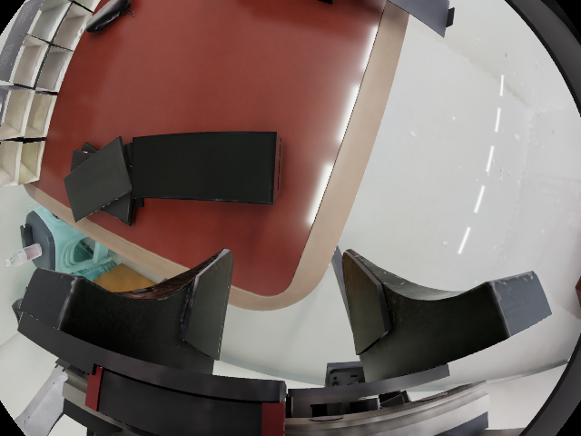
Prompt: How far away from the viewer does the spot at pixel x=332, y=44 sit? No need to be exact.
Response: ~28cm.

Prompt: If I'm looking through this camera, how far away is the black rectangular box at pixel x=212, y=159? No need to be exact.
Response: ~23cm.

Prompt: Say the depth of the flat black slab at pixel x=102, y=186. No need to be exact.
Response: ~29cm.

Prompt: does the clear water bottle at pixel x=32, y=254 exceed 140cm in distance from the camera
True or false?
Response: False.

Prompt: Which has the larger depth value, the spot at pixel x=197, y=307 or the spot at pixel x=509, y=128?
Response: The spot at pixel x=509, y=128.

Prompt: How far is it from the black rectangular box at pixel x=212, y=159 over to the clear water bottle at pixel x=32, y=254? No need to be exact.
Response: ~115cm.

